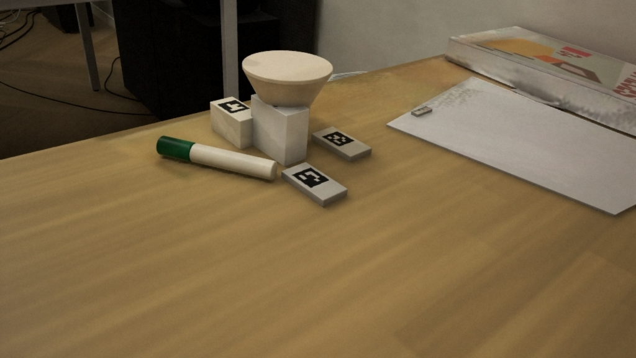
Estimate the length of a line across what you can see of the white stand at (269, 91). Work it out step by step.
Actual size ≈ 10.7 cm
Endpoints: (253, 145), (283, 50)
Size in the image = √((283 − 253)² + (145 − 50)²) = 100 px
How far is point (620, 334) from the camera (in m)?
0.334
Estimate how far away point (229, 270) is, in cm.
35.9
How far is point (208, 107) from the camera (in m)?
1.583
